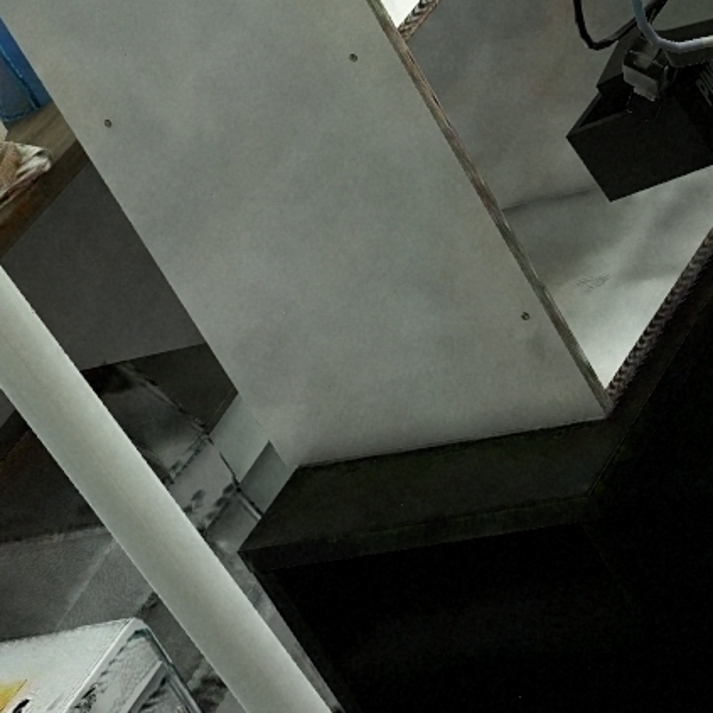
Depth of the small black box @ (624, 159) from the viewer?
A: 3.82m B: 2.25m

B: 2.25m

Depth of point (552, 361) from the viewer?
A: 3.11m B: 1.10m C: 1.56m D: 2.20m

D: 2.20m

Depth of point (32, 563) from the viewer?
A: 2.96m B: 5.98m C: 24.41m D: 12.08m

A: 2.96m

Depth of point (112, 332) from the viewer?
A: 0.34m B: 0.73m C: 3.43m D: 1.58m

C: 3.43m

Depth of point (553, 27) from the viewer?
A: 3.63m B: 2.42m

B: 2.42m

Depth of point (275, 213) from the viewer?
A: 2.24m B: 7.70m C: 4.15m D: 14.30m

A: 2.24m

